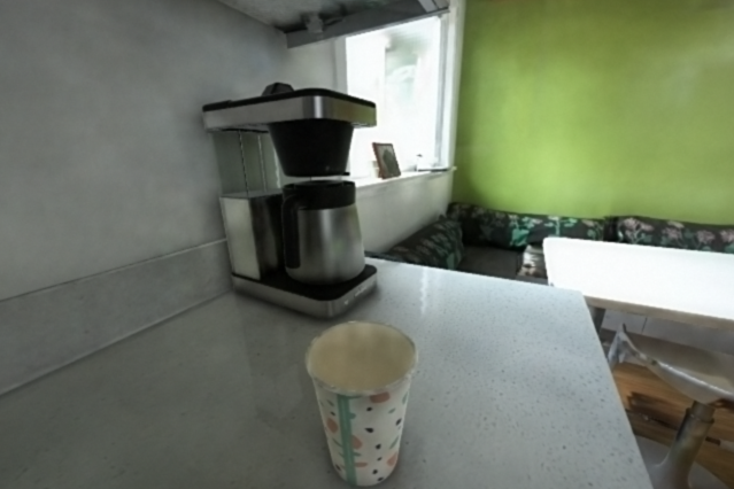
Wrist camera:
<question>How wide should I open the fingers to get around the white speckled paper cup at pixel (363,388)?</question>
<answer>approximately 70 mm</answer>
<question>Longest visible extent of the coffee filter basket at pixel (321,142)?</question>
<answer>approximately 119 mm</answer>
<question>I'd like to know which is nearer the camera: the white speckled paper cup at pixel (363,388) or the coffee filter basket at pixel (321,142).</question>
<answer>the white speckled paper cup</answer>
